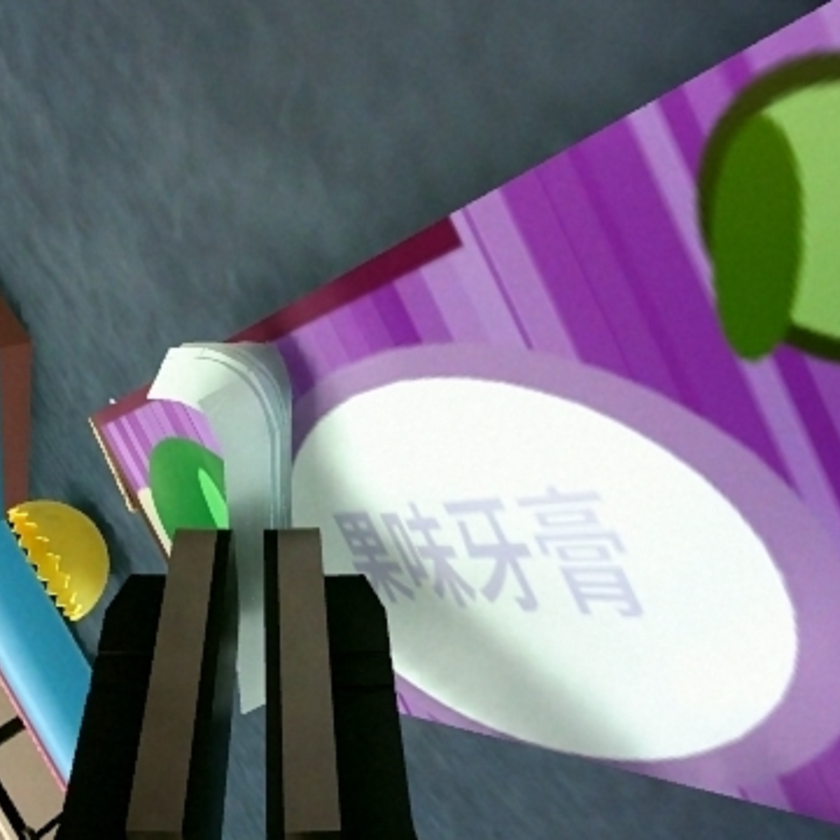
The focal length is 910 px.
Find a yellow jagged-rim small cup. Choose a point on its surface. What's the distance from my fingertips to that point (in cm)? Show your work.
Where the fingertips would meet: pixel (248, 619), depth ≈ 11.0 cm
Yellow jagged-rim small cup: pixel (68, 558), depth ≈ 33.5 cm
Forward = object depth - fingertip depth = 33.5 - 11.0 = 22.5 cm
Right of the fingertips ≈ -7.8 cm
Down from the fingertips ≈ 2.7 cm
Distance = √(forward² + right² + down²) = √(22.5² + (-7.8)² + 2.7²) = 24.0 cm
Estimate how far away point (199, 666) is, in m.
0.093
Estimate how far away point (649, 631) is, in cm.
7.8
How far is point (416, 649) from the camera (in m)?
0.112
